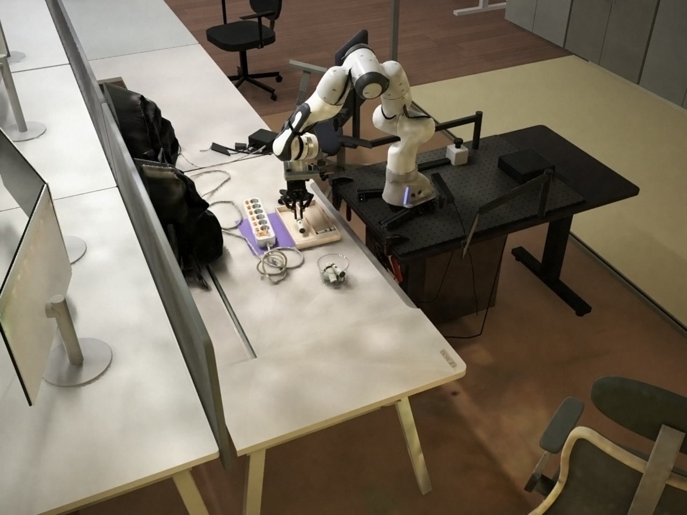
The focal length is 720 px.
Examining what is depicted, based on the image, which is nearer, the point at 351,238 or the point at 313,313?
the point at 313,313

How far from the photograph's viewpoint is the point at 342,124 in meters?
3.989

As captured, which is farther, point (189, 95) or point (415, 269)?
point (189, 95)

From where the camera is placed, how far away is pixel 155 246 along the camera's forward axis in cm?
228.7

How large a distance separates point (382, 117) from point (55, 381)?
1.469m

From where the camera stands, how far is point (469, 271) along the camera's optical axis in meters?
3.383

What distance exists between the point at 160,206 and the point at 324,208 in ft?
2.552

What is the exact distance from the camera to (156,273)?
8.261 ft

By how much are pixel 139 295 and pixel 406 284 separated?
1.388 meters

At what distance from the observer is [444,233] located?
9.259 feet

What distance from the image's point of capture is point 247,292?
2574 mm

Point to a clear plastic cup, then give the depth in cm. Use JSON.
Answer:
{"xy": [334, 257], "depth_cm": 264.0}

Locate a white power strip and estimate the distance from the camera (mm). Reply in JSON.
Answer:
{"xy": [254, 218], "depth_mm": 2892}

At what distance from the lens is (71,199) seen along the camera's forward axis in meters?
3.089

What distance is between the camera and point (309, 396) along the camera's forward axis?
2.172 metres

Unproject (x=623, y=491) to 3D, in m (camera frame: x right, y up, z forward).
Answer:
(0.700, -0.584, 1.792)

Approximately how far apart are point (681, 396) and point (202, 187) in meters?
2.179

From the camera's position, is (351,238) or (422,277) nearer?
(351,238)

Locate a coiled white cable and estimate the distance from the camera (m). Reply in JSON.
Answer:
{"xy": [269, 255], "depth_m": 2.600}

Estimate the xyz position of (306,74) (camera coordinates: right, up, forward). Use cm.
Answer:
(-23.4, 114.9, 450.4)
